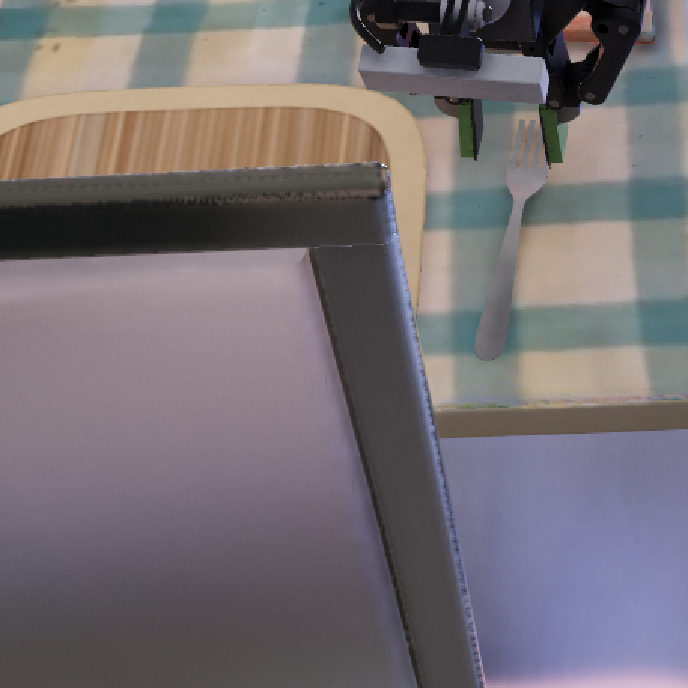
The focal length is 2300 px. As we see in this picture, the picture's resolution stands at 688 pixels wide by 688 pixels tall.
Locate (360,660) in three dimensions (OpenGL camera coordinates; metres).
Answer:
(0.008, -0.158, -1.160)

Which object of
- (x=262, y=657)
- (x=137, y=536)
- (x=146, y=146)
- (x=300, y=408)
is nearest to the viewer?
(x=300, y=408)

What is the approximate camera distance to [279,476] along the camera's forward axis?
1.002m

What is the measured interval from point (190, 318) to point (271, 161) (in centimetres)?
38.0

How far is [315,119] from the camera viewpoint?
1283 mm

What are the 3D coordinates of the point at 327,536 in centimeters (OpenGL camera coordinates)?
(-0.7, -8.7, -104.9)

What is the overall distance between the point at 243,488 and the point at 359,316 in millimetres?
137

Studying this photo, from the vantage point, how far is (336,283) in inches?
35.03

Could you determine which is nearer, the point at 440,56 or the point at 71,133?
the point at 440,56

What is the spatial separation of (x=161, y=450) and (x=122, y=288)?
0.119 metres

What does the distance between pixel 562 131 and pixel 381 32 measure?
11.1 cm

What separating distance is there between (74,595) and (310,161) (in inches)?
11.39

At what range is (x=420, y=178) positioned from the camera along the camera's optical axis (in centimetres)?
124.3

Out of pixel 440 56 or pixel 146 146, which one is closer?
pixel 440 56

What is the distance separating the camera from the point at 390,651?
1155 millimetres

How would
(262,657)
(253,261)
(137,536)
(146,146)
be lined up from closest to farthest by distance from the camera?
(253,261), (137,536), (262,657), (146,146)

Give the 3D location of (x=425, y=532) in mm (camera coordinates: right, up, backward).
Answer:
(37, -87, -1063)

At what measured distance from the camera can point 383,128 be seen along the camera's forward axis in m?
1.272

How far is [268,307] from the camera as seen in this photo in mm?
889

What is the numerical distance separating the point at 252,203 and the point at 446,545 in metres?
0.279

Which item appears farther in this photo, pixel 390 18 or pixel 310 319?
pixel 390 18

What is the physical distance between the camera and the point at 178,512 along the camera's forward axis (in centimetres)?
103.3

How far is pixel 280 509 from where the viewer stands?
1028 mm
